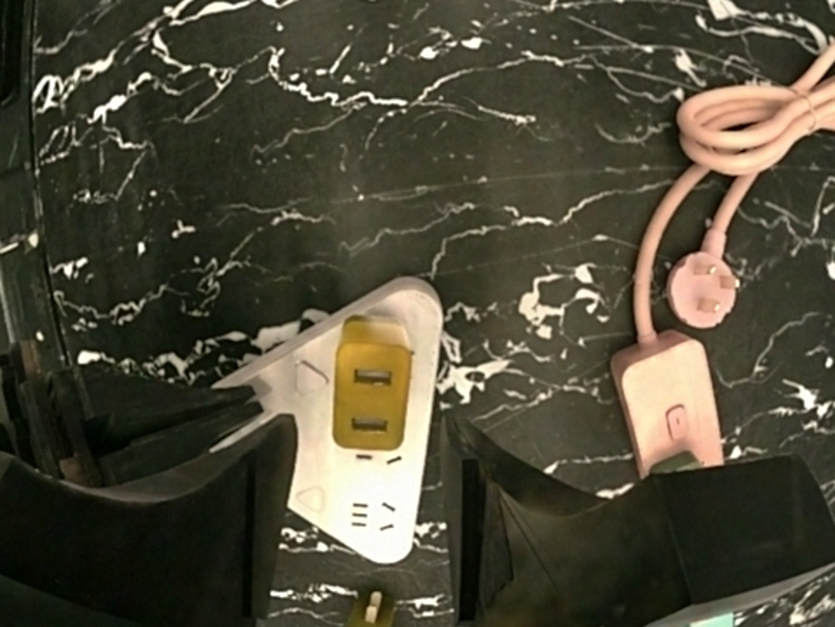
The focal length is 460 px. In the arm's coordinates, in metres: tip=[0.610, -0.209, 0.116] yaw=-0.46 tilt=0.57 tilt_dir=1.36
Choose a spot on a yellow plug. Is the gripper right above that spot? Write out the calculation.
Yellow plug: at (360, 398)
Spot straight below the gripper: (386, 388)
Offset right in the image ≈ -0.009 m
Offset up in the image ≈ -0.004 m
Image right, in the arm's axes = (cos(yaw), sin(yaw)) = (cos(-0.46), sin(-0.46)) = (0.896, -0.444)
Image up, in the arm's axes = (-sin(yaw), cos(yaw)) = (0.444, 0.896)
Move = offset right × image right + offset up × image up = -0.009 × (0.896, -0.444) + (-0.004) × (0.444, 0.896) = (-0.010, 0.000) m
New position = tip + move = (0.610, -0.209) + (-0.010, 0.000) = (0.600, -0.209) m
Length of the move = √((-0.010)² + 0.000²) = 0.010 m
Lined up (within 0.02 m)? 0.010 < 0.02, so yes
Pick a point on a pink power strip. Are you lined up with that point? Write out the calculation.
Pink power strip: at (670, 398)
Spot straight below the gripper: (386, 388)
Offset right in the image ≈ 0.125 m
Offset up in the image ≈ -0.018 m
Image right, in the arm's axes = (cos(yaw), sin(yaw)) = (cos(-0.46), sin(-0.46)) = (0.896, -0.444)
Image up, in the arm's axes = (-sin(yaw), cos(yaw)) = (0.444, 0.896)
Move = offset right × image right + offset up × image up = 0.125 × (0.896, -0.444) + (-0.018) × (0.444, 0.896) = (0.104, -0.072) m
New position = tip + move = (0.610, -0.209) + (0.104, -0.072) = (0.714, -0.281) m
Length of the move = √(0.104² + (-0.072)²) = 0.126 m
Lined up (within 0.02 m)? 0.126 ≥ 0.02, so no
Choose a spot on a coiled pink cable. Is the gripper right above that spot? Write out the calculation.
Coiled pink cable: at (796, 105)
Spot straight below the gripper: (386, 388)
Offset right in the image ≈ 0.190 m
Offset up in the image ≈ 0.129 m
Image right, in the arm's axes = (cos(yaw), sin(yaw)) = (cos(-0.46), sin(-0.46)) = (0.896, -0.444)
Image up, in the arm's axes = (-sin(yaw), cos(yaw)) = (0.444, 0.896)
Move = offset right × image right + offset up × image up = 0.190 × (0.896, -0.444) + 0.129 × (0.444, 0.896) = (0.228, 0.031) m
New position = tip + move = (0.610, -0.209) + (0.228, 0.031) = (0.838, -0.178) m
Length of the move = √(0.228² + 0.031²) = 0.230 m
Lined up (within 0.02 m)? 0.230 ≥ 0.02, so no
